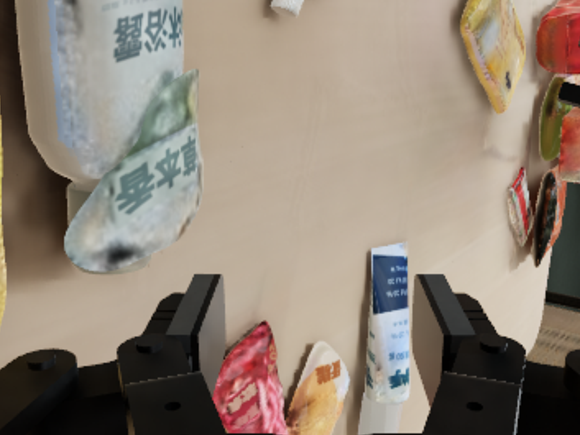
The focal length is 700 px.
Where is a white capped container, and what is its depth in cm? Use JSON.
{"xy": [385, 284], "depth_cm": 57.1}
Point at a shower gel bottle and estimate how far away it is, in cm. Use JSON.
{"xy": [86, 63], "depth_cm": 25.0}
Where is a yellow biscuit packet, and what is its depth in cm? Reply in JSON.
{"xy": [498, 17], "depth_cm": 65.0}
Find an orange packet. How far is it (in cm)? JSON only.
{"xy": [326, 389], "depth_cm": 50.2}
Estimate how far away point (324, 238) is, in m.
0.498
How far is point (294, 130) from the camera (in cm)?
44.1
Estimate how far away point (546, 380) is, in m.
0.130
